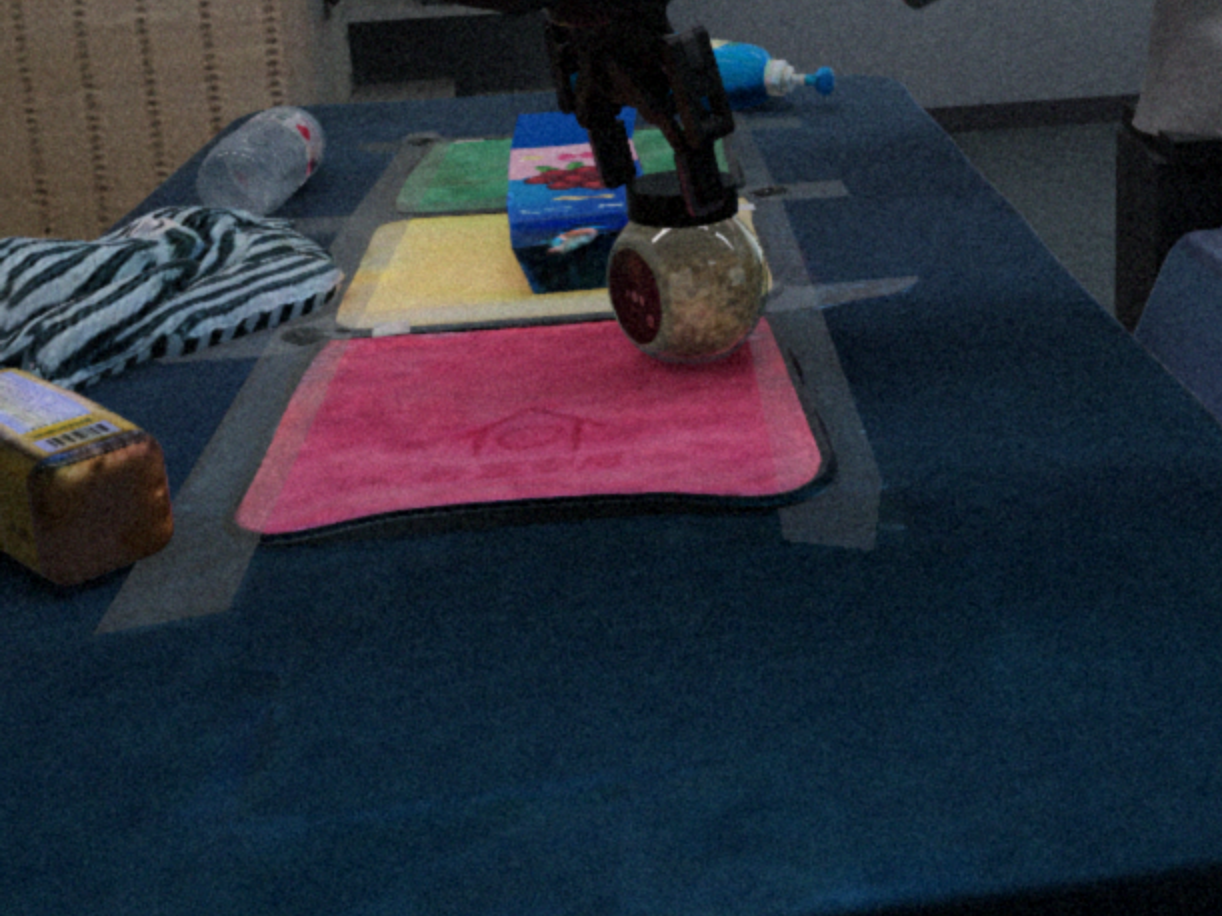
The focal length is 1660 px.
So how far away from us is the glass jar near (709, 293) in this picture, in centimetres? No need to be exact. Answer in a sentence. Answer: The glass jar near (709, 293) appears at a camera distance of 92 cm.
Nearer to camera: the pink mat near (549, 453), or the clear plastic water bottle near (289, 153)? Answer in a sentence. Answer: Of the pink mat near (549, 453) and the clear plastic water bottle near (289, 153), the lower depth value goes to the pink mat.
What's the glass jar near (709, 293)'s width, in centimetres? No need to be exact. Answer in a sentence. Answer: Side to side, the width of the glass jar near (709, 293) is about 9 cm.
